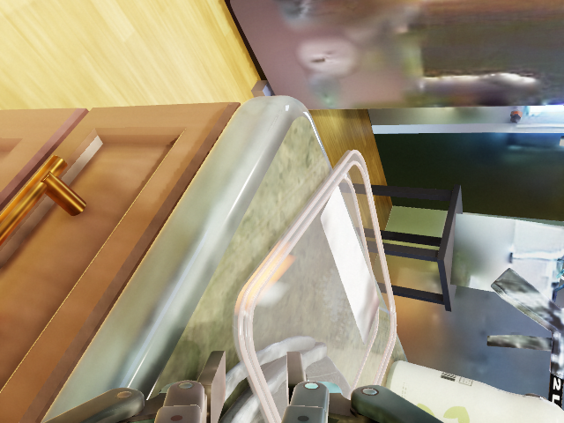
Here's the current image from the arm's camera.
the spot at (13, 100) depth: 967 mm
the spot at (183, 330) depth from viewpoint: 174 mm
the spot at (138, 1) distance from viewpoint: 1232 mm
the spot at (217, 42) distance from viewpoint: 1540 mm
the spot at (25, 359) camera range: 206 mm
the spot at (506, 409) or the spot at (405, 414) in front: the spot at (405, 414)
